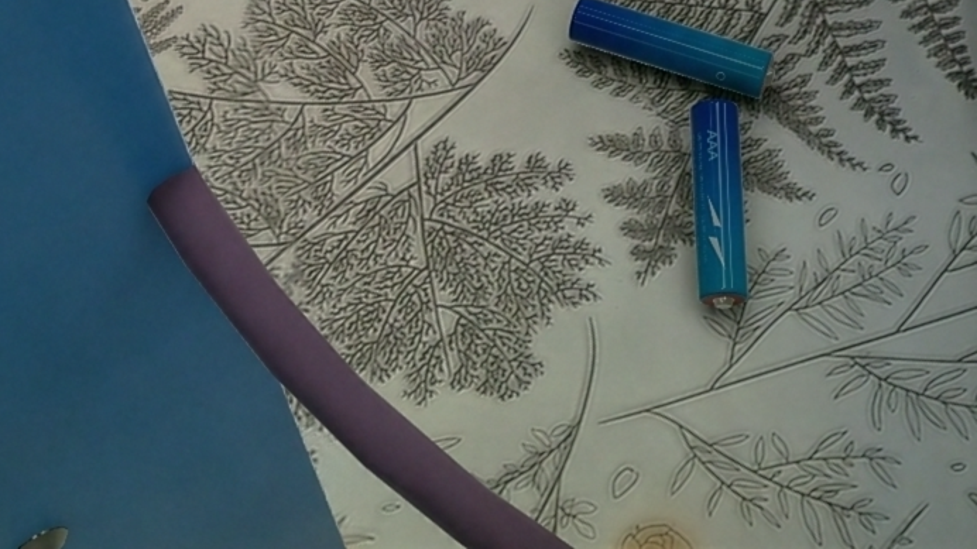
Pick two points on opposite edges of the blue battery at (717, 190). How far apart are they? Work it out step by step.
Actual span: about 4.5 cm
Edges: (713, 99), (724, 308)
Span in pixels = sqrt((724 - 713)^2 + (308 - 99)^2) = 209 px
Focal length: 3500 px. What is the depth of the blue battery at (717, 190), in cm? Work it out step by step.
Distance from the camera = focal length * actual span / span in pixels = 3500 * 4.5 / 209 = 75.4 cm
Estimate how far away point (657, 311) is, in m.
0.731
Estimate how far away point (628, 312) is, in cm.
73.1
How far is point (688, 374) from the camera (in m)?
0.725
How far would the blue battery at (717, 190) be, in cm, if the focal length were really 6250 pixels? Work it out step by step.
Distance from the camera = focal length * actual span / span in pixels = 6250 * 4.5 / 209 = 134.6 cm
